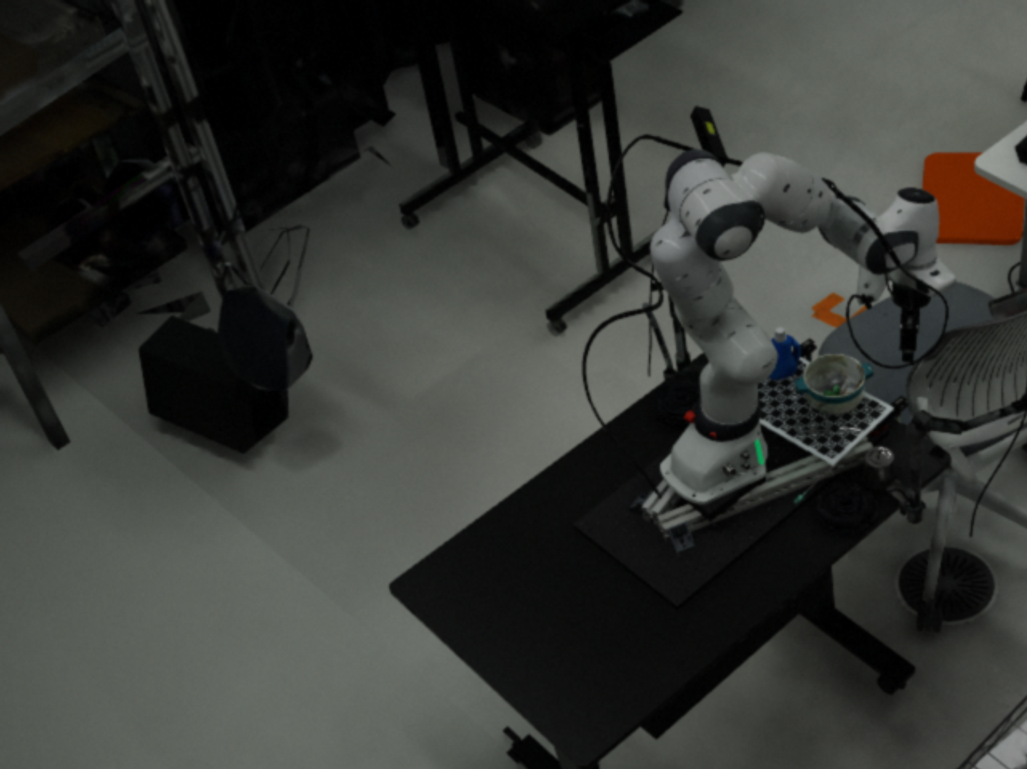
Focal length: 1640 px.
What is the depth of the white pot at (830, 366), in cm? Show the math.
Real size ≈ 13.3 cm
Edge pixels: (804, 369), (863, 396)
Size in pixels = √((863 − 804)² + (396 − 369)²) = 65 px
Distance = focal length × real size / size in pixels = 1640 × 13.3 / 65 = 335.6 cm
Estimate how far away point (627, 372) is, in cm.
470.5
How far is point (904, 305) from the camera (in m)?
3.132
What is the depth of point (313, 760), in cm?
392.5
